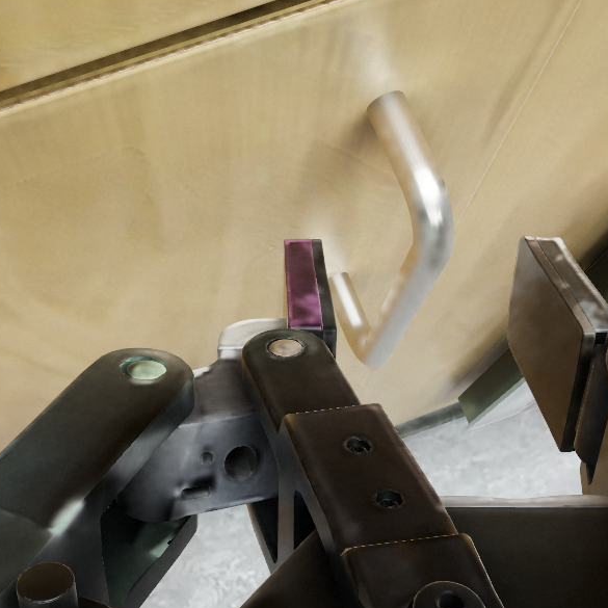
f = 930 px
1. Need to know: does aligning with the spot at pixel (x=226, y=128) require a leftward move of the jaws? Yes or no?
Yes.
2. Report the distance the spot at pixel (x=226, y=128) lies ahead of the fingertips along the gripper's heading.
0.8 centimetres.
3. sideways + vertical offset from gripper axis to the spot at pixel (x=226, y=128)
3.5 centimetres left, 2.7 centimetres up.
